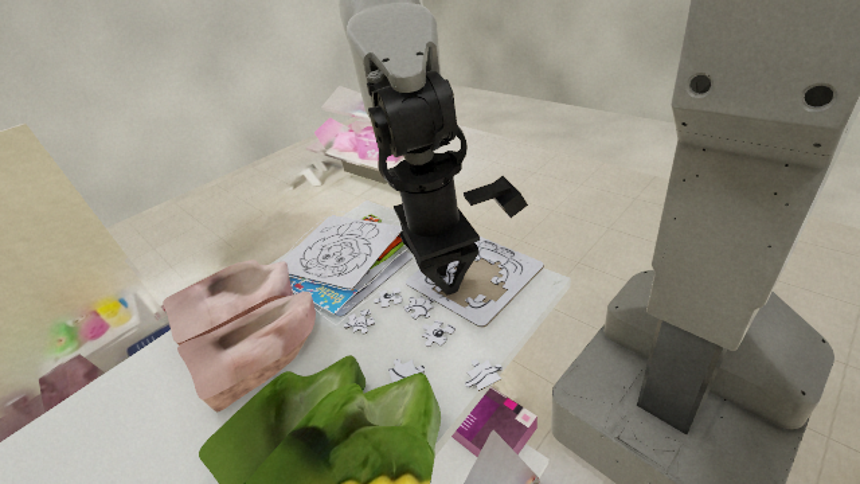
**camera to the puzzle located at (332, 257) distance pls
A rough figure will do. Say it as you would aloud.**
fifty-eight centimetres

**What is the length of the pink block located at (210, 299) at its widest or tallest, whichever is longer? A rough figure will do. Say it as you would aloud.**
fifteen centimetres

**Tell me the distance from the camera to the pink block located at (210, 299). A rough figure will do. Say it as you would aloud.**
fifty-two centimetres

